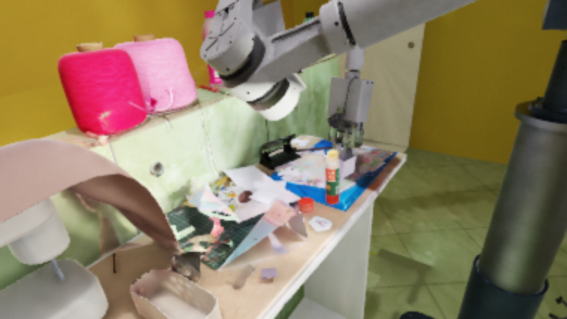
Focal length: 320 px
- What depth does the camera see the open glue stick at (333, 187) at?
- 27.5 in
- From the hot pink yarn cone at (115, 103), how far is the black hole punch at (273, 160)?
- 18.0 in
- How much farther from the viewer is the hot pink yarn cone at (115, 103) than the spot at (121, 170)?
- 7.4 in
- Let me know the depth of the black hole punch at (273, 160).
- 36.3 in
